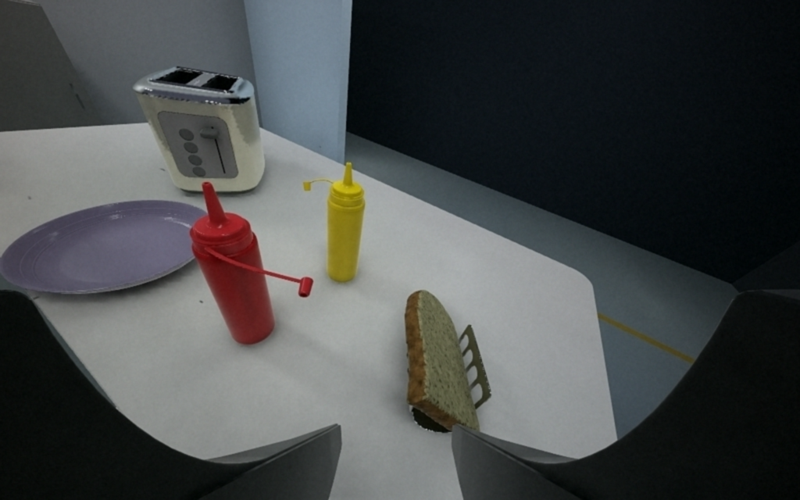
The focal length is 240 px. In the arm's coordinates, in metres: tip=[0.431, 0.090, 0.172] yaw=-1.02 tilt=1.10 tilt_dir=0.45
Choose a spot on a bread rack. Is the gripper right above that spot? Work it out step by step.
Bread rack: pixel (476, 353)
Going straight down, the gripper lands at: (361, 485)
Offset right in the picture ~ 0.111 m
Offset up in the picture ~ 0.102 m
Picture right, in the arm's axes = (cos(yaw), sin(yaw)) = (cos(-1.02), sin(-1.02)) = (0.523, -0.852)
Picture up, in the arm's axes = (-sin(yaw), cos(yaw)) = (0.852, 0.523)
Move = offset right * picture right + offset up * picture up = 0.111 * (0.523, -0.852) + 0.102 * (0.852, 0.523) = (0.145, -0.041) m
Target = tip + move = (0.431, 0.090) + (0.145, -0.041) = (0.576, 0.049) m
Distance to move = sqrt(0.145**2 + (-0.041)**2) = 0.151 m
Lined up (within 0.02 m)? 0.151 >= 0.02, so no
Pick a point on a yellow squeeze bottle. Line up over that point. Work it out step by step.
Yellow squeeze bottle: pixel (338, 218)
Going straight down, the gripper lands at: (361, 485)
Offset right in the picture ~ -0.066 m
Offset up in the picture ~ 0.223 m
Picture right, in the arm's axes = (cos(yaw), sin(yaw)) = (cos(-1.02), sin(-1.02)) = (0.523, -0.852)
Picture up, in the arm's axes = (-sin(yaw), cos(yaw)) = (0.852, 0.523)
Move = offset right * picture right + offset up * picture up = -0.066 * (0.523, -0.852) + 0.223 * (0.852, 0.523) = (0.155, 0.173) m
Target = tip + move = (0.431, 0.090) + (0.155, 0.173) = (0.586, 0.263) m
Distance to move = sqrt(0.155**2 + 0.173**2) = 0.232 m
Lined up already (within 0.02 m)? 0.232 >= 0.02, so no
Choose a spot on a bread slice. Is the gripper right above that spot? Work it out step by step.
Bread slice: pixel (441, 344)
Going straight down, the gripper lands at: (361, 485)
Offset right in the picture ~ 0.066 m
Offset up in the picture ~ 0.102 m
Picture right, in the arm's axes = (cos(yaw), sin(yaw)) = (cos(-1.02), sin(-1.02)) = (0.523, -0.852)
Picture up, in the arm's axes = (-sin(yaw), cos(yaw)) = (0.852, 0.523)
Move = offset right * picture right + offset up * picture up = 0.066 * (0.523, -0.852) + 0.102 * (0.852, 0.523) = (0.121, -0.003) m
Target = tip + move = (0.431, 0.090) + (0.121, -0.003) = (0.552, 0.087) m
Distance to move = sqrt(0.121**2 + (-0.003)**2) = 0.121 m
Lined up (within 0.02 m)? 0.121 >= 0.02, so no
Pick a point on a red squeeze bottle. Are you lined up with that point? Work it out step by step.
Red squeeze bottle: pixel (253, 320)
Going straight down, the gripper lands at: (361, 485)
Offset right in the picture ~ -0.132 m
Offset up in the picture ~ 0.116 m
Picture right, in the arm's axes = (cos(yaw), sin(yaw)) = (cos(-1.02), sin(-1.02)) = (0.523, -0.852)
Picture up, in the arm's axes = (-sin(yaw), cos(yaw)) = (0.852, 0.523)
Move = offset right * picture right + offset up * picture up = -0.132 * (0.523, -0.852) + 0.116 * (0.852, 0.523) = (0.030, 0.173) m
Target = tip + move = (0.431, 0.090) + (0.030, 0.173) = (0.461, 0.263) m
Distance to move = sqrt(0.030**2 + 0.173**2) = 0.176 m
Lined up (within 0.02 m)? 0.176 >= 0.02, so no
